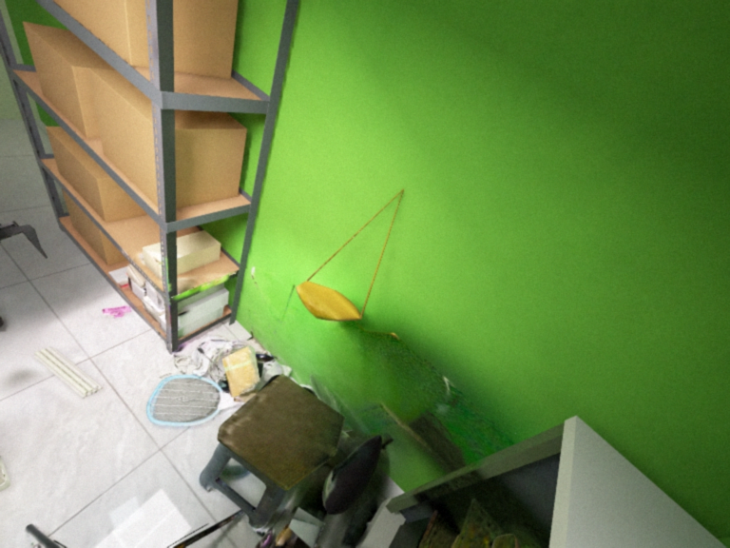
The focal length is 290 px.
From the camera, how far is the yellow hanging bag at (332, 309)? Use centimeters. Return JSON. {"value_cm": 91.7}
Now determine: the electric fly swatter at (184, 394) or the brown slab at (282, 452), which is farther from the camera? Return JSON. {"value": "electric fly swatter"}
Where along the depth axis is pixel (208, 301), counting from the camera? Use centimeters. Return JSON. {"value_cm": 132.2}
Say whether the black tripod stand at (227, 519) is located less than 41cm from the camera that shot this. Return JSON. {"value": false}
